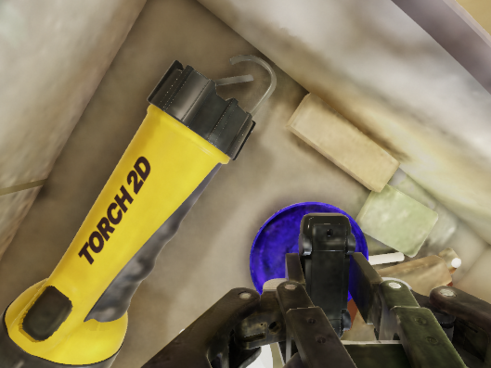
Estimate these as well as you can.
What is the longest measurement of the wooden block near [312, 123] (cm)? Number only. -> 8
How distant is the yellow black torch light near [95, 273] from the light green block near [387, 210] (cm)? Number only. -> 19
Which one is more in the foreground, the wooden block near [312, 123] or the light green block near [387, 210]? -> wooden block
